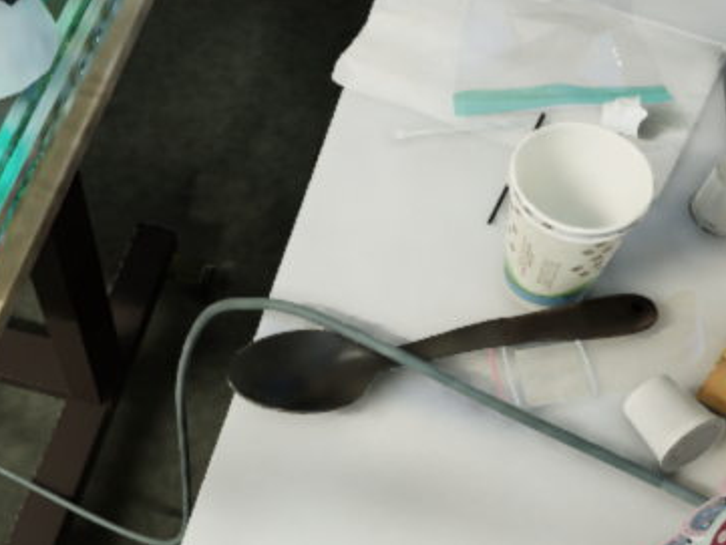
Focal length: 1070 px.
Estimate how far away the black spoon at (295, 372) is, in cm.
74.8
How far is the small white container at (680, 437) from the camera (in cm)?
70.2
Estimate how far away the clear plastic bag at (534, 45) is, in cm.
84.5
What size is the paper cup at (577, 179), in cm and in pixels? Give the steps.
True span ~ 9.0 cm
Opposite edges: (510, 179), (653, 179)
Apparent span = 653 - 510 = 143 px
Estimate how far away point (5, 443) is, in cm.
169.4
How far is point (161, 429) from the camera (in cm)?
169.2
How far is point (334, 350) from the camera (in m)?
0.75
